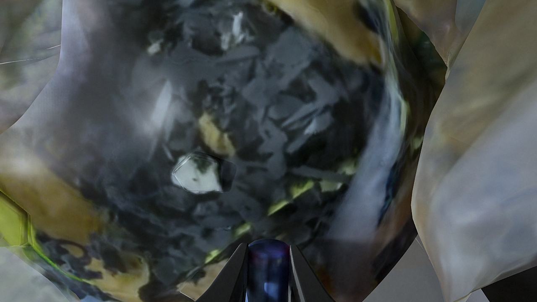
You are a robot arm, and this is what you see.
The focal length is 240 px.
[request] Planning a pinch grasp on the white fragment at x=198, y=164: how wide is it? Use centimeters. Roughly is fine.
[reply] 2 centimeters
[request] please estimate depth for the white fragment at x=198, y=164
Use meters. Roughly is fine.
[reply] 0.10 meters
